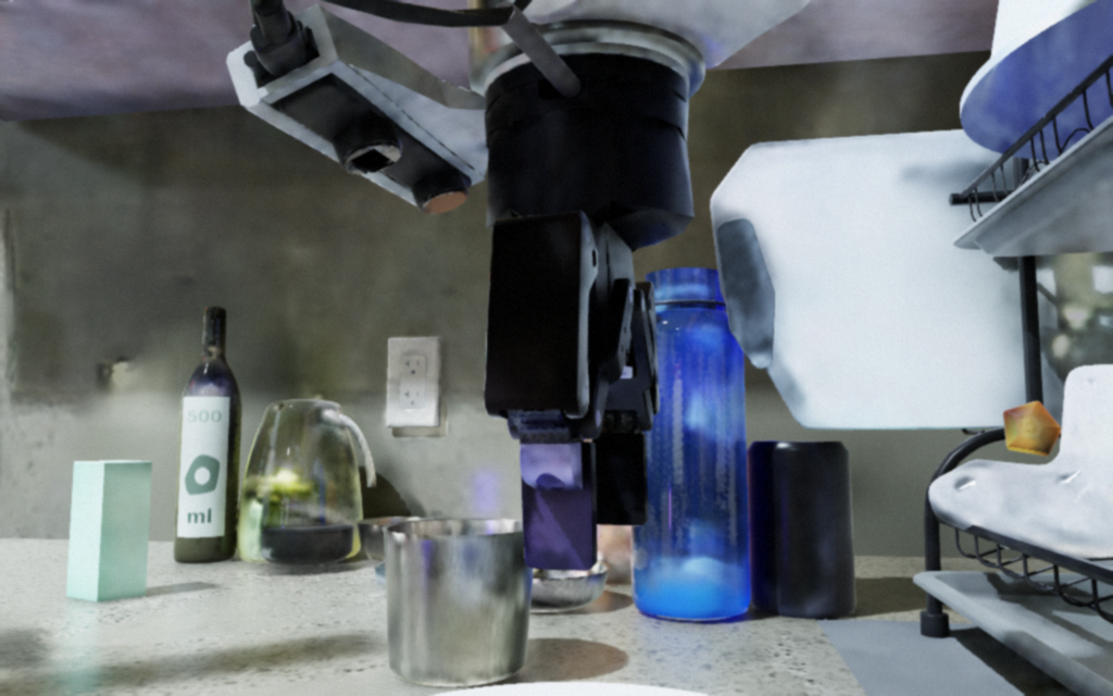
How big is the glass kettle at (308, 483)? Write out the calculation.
True span ≈ 18.3 cm
Edges: (297, 565), (320, 400)
Apparent span = √((320 - 297)² + (565 - 400)²) = 167 px
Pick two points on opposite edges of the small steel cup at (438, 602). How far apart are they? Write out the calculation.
True span ≈ 8.3 cm
Edges: (387, 605), (531, 598)
Apparent span = √((531 - 387)² + (605 - 598)²) = 144 px
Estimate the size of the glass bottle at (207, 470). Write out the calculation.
True span ≈ 28.4 cm
Edges: (204, 563), (215, 305)
Apparent span = √((215 - 204)² + (563 - 305)²) = 258 px
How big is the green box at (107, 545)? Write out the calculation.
True span ≈ 11.6 cm
Edges: (105, 601), (112, 461)
Apparent span = √((112 - 105)² + (601 - 461)²) = 140 px
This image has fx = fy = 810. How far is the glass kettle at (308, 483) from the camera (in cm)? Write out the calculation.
Distance from the camera = focal length × true span / apparent span = 810 × 18.3 / 167 = 88.8 cm
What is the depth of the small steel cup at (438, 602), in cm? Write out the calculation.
Distance from the camera = focal length × true span / apparent span = 810 × 8.3 / 144 = 46.7 cm
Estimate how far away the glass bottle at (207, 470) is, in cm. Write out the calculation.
Distance from the camera = focal length × true span / apparent span = 810 × 28.4 / 258 = 89.2 cm
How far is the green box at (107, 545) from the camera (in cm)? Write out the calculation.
Distance from the camera = focal length × true span / apparent span = 810 × 11.6 / 140 = 67.1 cm
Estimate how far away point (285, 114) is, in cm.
26.1
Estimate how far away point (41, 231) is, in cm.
114.4
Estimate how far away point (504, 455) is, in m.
1.002
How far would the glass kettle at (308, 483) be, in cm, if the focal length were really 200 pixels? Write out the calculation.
Distance from the camera = focal length × true span / apparent span = 200 × 18.3 / 167 = 21.9 cm
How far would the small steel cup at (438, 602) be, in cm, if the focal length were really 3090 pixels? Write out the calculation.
Distance from the camera = focal length × true span / apparent span = 3090 × 8.3 / 144 = 178.1 cm
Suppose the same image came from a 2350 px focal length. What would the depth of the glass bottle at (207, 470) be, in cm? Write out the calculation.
Distance from the camera = focal length × true span / apparent span = 2350 × 28.4 / 258 = 258.7 cm
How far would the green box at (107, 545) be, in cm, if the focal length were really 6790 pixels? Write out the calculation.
Distance from the camera = focal length × true span / apparent span = 6790 × 11.6 / 140 = 562.6 cm
